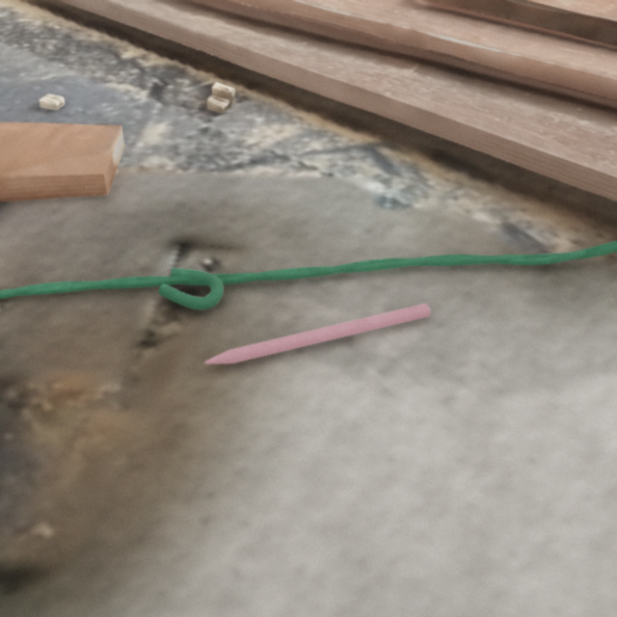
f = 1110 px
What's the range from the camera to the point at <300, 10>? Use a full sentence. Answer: The distance between the camera and the point at <300, 10> comes out to 35.7 in.
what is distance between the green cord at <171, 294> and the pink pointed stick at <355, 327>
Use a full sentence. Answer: Going straight from the green cord at <171, 294> to the pink pointed stick at <355, 327> covers 4.5 in.
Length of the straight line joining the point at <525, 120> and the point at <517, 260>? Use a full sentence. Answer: The vector from the point at <525, 120> to the point at <517, 260> has a length of 5.2 in.
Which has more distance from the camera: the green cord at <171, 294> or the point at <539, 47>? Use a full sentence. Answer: Comparing how far the point at <539, 47> and the green cord at <171, 294> are from the camera, the farther is the point at <539, 47>.
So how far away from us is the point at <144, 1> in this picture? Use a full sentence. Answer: In camera coordinates, the point at <144, 1> has a depth of 38.5 in.
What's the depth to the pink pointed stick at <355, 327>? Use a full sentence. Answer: The pink pointed stick at <355, 327> lies at roughly 25.5 in from the camera.
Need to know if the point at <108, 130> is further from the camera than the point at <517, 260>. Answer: Yes.
